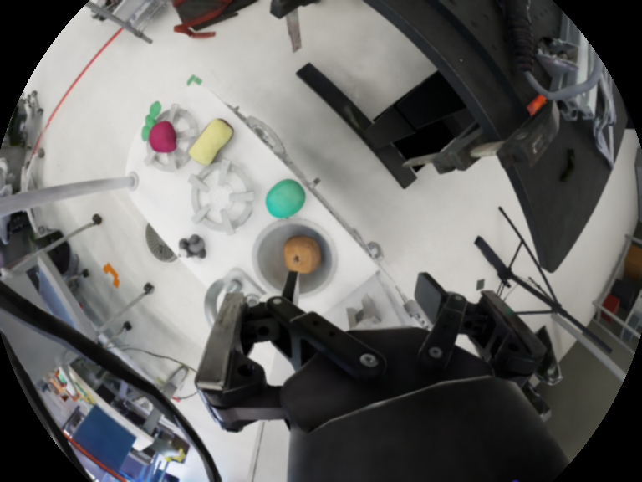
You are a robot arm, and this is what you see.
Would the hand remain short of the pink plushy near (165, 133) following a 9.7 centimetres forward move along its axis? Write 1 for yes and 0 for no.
1
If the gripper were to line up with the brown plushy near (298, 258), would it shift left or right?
left
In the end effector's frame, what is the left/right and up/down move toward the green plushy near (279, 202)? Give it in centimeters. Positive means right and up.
[-9, +3]
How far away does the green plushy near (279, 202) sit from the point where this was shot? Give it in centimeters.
34
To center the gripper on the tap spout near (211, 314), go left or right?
left
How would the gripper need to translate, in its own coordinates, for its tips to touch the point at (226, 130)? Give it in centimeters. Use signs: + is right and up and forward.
[-18, +15, +22]
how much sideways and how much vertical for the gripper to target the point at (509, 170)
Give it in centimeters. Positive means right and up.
[+14, +9]
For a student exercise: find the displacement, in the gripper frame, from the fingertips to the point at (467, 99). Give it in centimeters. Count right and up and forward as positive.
[+9, +15, +1]
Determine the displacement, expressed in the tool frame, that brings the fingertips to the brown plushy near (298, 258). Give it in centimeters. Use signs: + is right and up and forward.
[-7, -9, +25]
